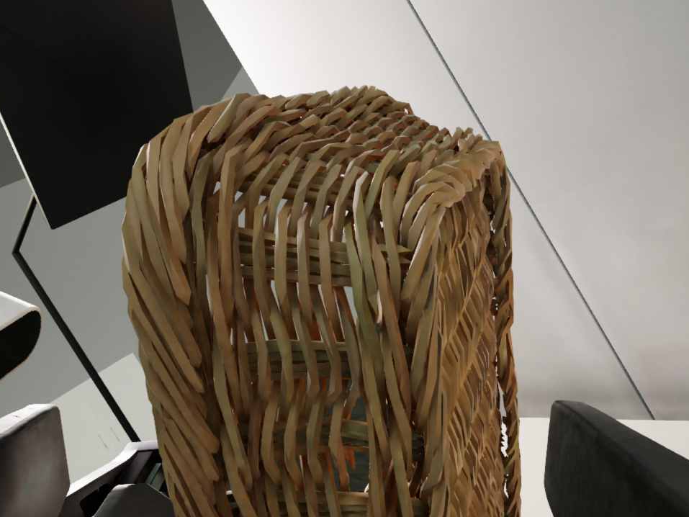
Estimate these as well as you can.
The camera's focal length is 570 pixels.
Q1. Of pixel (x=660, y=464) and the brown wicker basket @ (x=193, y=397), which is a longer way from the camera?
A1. The brown wicker basket @ (x=193, y=397)

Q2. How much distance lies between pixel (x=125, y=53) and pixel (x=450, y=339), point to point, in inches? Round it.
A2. ~42 in

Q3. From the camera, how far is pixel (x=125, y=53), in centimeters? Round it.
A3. ~105 cm

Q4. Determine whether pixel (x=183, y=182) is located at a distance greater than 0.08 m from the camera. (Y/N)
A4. Y

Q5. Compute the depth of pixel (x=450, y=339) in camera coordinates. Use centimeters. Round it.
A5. ~18 cm

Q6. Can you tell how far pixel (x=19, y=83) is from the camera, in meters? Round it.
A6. ~0.95 m

